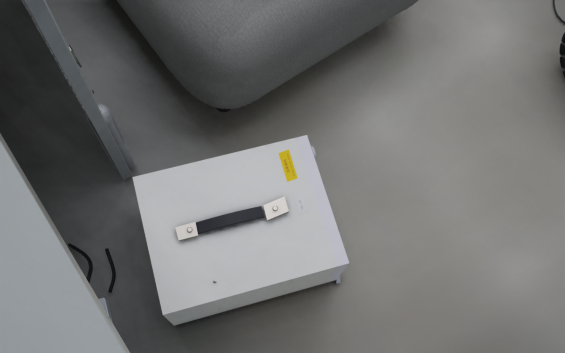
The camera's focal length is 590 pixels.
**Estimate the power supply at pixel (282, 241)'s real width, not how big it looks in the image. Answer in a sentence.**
Side to side, the width of the power supply at pixel (282, 241) is about 12.5 inches.

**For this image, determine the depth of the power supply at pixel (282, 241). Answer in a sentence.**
The depth of the power supply at pixel (282, 241) is 39.6 inches.

